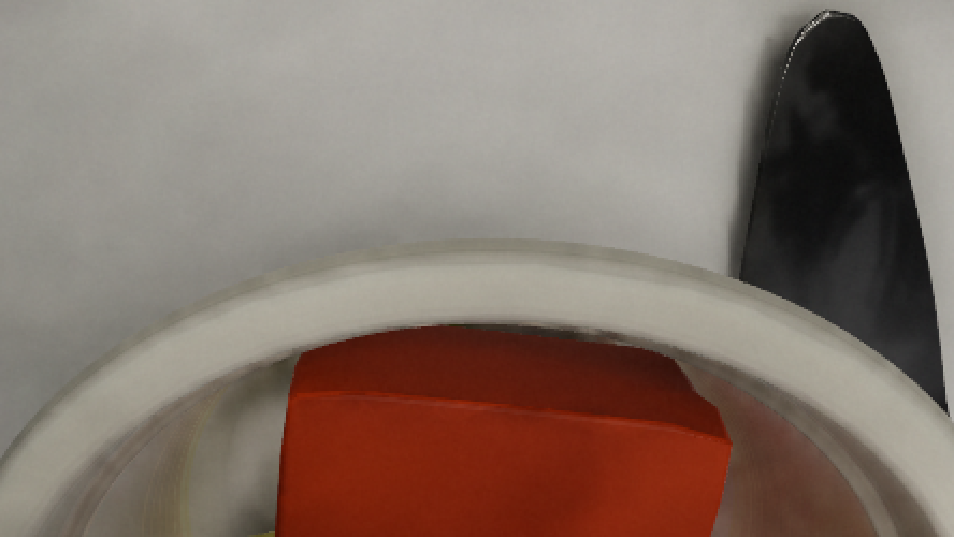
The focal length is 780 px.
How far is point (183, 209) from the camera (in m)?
0.146
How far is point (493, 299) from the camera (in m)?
0.084
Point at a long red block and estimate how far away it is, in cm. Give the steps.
Position in the image: (490, 411)
Endpoints: (281, 441), (723, 485)
Apparent size = √((723 − 281)² + (485 − 441)²) = 444 px
True size ≈ 5.9 cm
Depth = focal length × true size ÷ apparent size = 780 × 5.9 ÷ 444 = 10.4 cm
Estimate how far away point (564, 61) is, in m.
0.132
